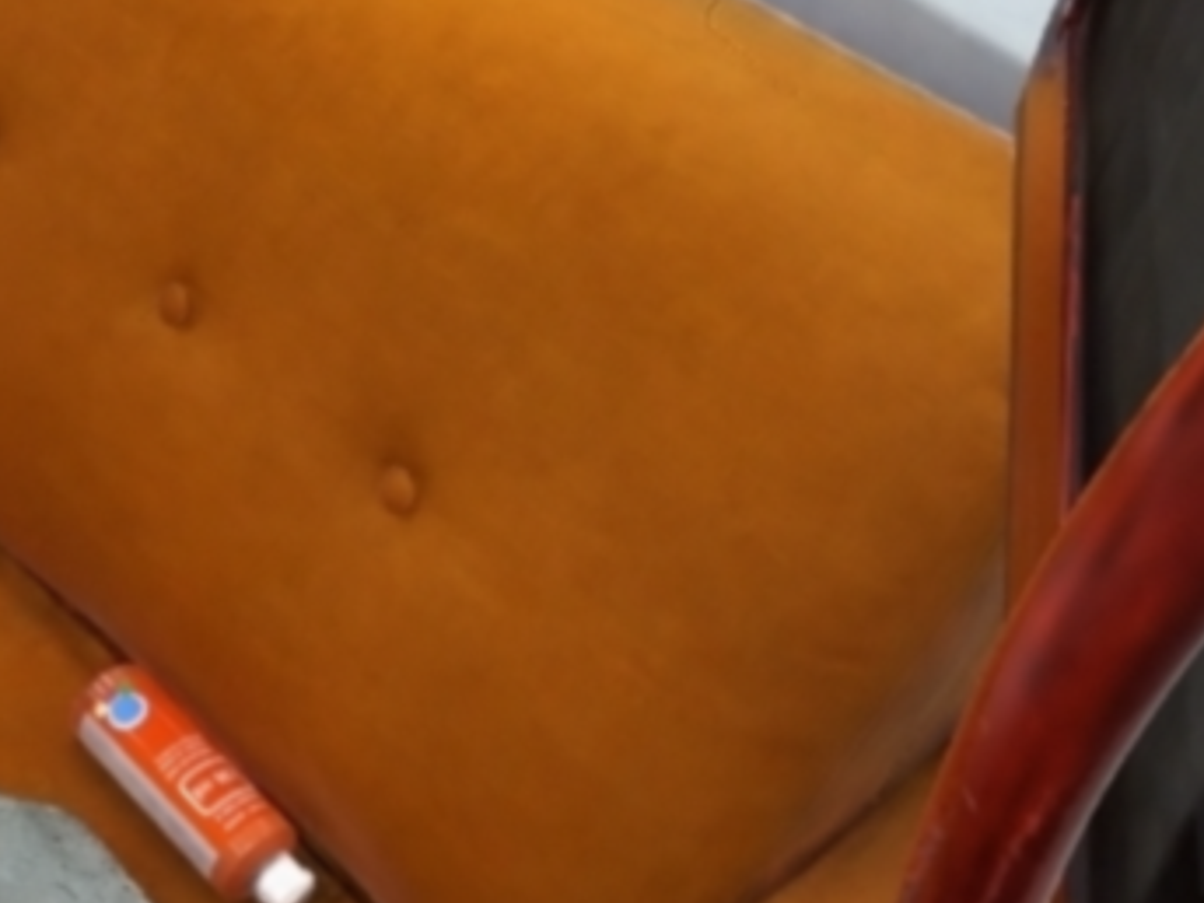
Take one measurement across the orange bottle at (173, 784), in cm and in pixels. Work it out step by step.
Actual span ~ 4.8 cm
Opposite edges: (145, 811), (216, 745)
Apparent span = sqrt((216 - 145)**2 + (811 - 745)**2) = 97 px
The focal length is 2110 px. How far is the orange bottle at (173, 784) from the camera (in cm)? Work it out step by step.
Distance from the camera = focal length * actual span / apparent span = 2110 * 4.8 / 97 = 104.4 cm
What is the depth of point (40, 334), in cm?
114.8
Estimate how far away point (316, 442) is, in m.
1.055
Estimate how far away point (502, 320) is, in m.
1.003
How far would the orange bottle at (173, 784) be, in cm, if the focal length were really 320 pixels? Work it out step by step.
Distance from the camera = focal length * actual span / apparent span = 320 * 4.8 / 97 = 15.8 cm
